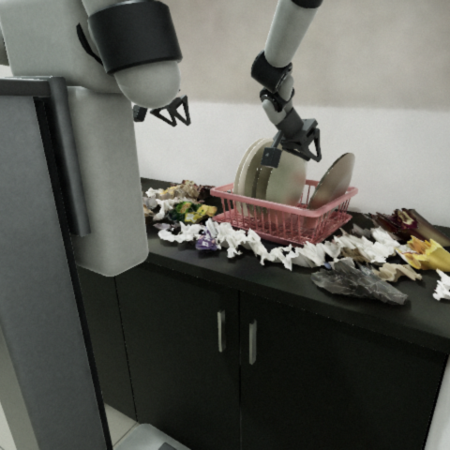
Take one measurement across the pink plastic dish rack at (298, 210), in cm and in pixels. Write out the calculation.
Physical size ≈ 38.2 cm
Edges: (221, 197), (344, 217)
Size in pixels = sqrt((344 - 221)^2 + (217 - 197)^2) = 125 px
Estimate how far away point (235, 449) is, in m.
0.99
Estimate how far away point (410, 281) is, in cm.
73.9
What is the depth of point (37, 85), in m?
0.41
